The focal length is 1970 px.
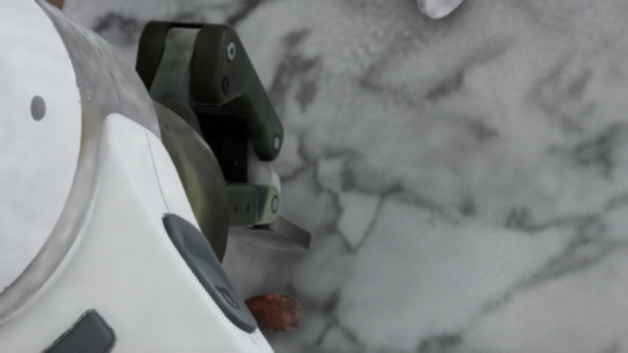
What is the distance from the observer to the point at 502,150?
2.106 ft

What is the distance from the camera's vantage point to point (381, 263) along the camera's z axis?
0.648m

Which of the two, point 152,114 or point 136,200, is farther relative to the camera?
point 152,114

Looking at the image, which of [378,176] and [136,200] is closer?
[136,200]

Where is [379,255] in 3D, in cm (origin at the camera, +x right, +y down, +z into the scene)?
(2.1, 2.6, 64.8)

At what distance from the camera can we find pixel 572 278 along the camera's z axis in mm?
625

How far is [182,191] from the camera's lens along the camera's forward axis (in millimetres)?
459

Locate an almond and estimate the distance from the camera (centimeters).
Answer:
[287,318], 64.5 centimeters

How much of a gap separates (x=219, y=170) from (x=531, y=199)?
0.149 meters

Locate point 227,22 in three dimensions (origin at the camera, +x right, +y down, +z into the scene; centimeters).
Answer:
(-3.0, -5.4, 68.6)

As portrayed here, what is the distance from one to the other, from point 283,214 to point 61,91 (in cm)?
24.9

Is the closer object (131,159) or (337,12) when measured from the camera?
(131,159)

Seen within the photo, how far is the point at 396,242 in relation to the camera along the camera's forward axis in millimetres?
647

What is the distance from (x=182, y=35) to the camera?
567 millimetres

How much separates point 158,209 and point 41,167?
1.35 inches

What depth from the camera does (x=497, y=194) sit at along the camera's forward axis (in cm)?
63.9

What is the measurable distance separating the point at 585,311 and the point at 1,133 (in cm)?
27.2

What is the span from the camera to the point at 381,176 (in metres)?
0.654
